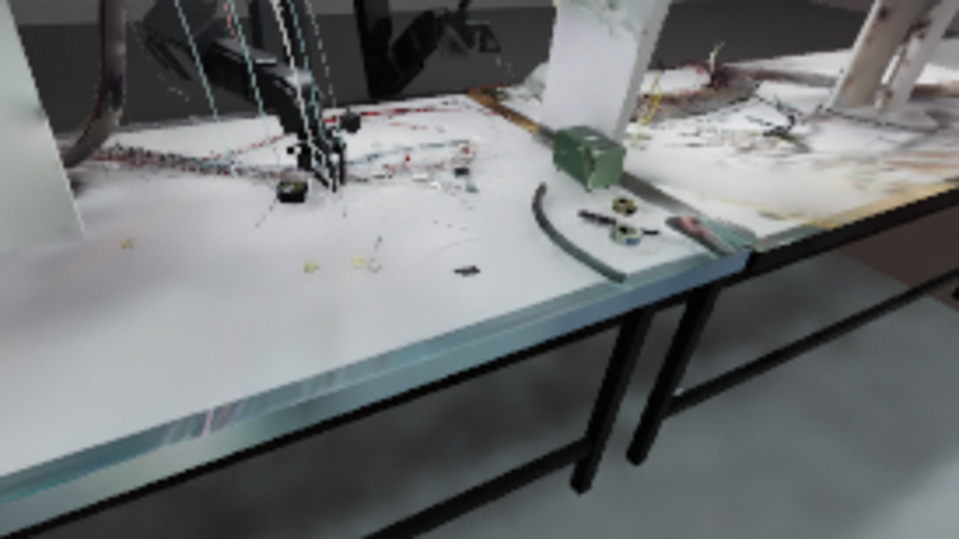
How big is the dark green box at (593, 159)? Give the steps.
Actual span ≈ 14.7 cm
Edge pixels: (553, 159), (625, 159)
Span in the image = 625 - 553 = 72 px
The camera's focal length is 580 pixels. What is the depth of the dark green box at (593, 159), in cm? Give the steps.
Depth = focal length · actual span / span in the image = 580 · 14.7 / 72 = 118.4 cm
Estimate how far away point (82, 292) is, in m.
0.796
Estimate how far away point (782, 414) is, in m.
1.786
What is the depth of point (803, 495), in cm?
155.0
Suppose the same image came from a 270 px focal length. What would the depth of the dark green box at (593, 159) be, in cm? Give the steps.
Depth = focal length · actual span / span in the image = 270 · 14.7 / 72 = 55.1 cm
